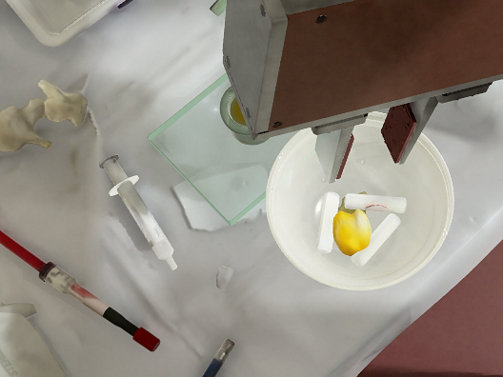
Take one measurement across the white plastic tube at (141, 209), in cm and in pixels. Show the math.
Real span ≈ 7.7 cm
Edges: (102, 158), (173, 250)
Span in pixels = √((173 - 102)² + (250 - 158)²) = 116 px
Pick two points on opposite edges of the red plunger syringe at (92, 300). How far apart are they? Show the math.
Real span ≈ 7.2 cm
Edges: (41, 267), (136, 330)
Span in pixels = √((136 - 41)² + (330 - 267)²) = 114 px
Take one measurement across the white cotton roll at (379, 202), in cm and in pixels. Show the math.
Real span ≈ 3.8 cm
Edges: (344, 200), (405, 205)
Span in pixels = √((405 - 344)² + (205 - 200)²) = 61 px
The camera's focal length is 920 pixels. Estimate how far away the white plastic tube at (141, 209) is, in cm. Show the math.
Depth = focal length · real span / span in pixels = 920 · 7.7 / 116 = 61.1 cm
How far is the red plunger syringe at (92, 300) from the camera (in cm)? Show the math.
Depth = focal length · real span / span in pixels = 920 · 7.2 / 114 = 58.1 cm
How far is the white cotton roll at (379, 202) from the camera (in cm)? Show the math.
Depth = focal length · real span / span in pixels = 920 · 3.8 / 61 = 57.3 cm
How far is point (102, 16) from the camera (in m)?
0.625
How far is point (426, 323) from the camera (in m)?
1.037
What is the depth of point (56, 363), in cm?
57.5
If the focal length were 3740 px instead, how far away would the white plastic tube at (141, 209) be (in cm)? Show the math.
Depth = focal length · real span / span in pixels = 3740 · 7.7 / 116 = 248.3 cm
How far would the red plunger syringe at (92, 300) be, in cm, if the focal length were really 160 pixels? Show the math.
Depth = focal length · real span / span in pixels = 160 · 7.2 / 114 = 10.1 cm
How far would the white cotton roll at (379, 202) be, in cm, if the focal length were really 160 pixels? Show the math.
Depth = focal length · real span / span in pixels = 160 · 3.8 / 61 = 10.0 cm
